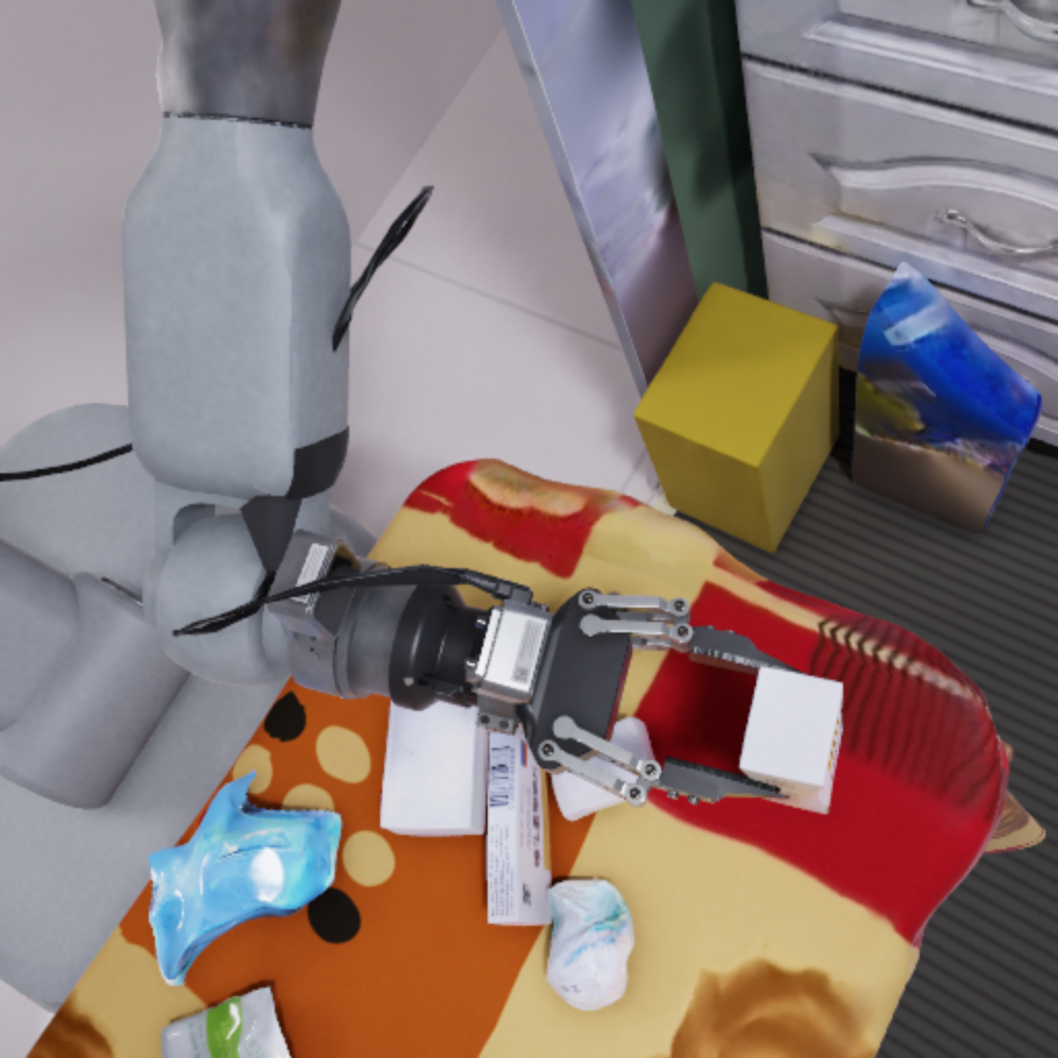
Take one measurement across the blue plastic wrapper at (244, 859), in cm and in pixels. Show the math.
Actual size ≈ 12.3 cm
Endpoints: (149, 920), (321, 810)
Size in pixels = √((321 - 149)² + (920 - 810)²) = 204 px
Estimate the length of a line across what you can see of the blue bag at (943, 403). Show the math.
Actual size ≈ 17.3 cm
Endpoints: (857, 361), (1026, 443)
Size in pixels = √((1026 - 857)² + (443 - 361)²) = 188 px
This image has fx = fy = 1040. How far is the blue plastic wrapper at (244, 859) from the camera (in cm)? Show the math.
Depth = focal length × actual size / size in pixels = 1040 × 12.3 / 204 = 62.7 cm
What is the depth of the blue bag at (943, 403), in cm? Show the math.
Depth = focal length × actual size / size in pixels = 1040 × 17.3 / 188 = 95.7 cm
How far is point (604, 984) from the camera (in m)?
0.581
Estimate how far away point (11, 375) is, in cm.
165.7
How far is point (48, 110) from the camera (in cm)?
187.4
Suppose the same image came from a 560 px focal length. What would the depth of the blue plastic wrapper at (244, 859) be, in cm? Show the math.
Depth = focal length × actual size / size in pixels = 560 × 12.3 / 204 = 33.8 cm
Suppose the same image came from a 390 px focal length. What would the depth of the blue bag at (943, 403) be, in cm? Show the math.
Depth = focal length × actual size / size in pixels = 390 × 17.3 / 188 = 35.9 cm
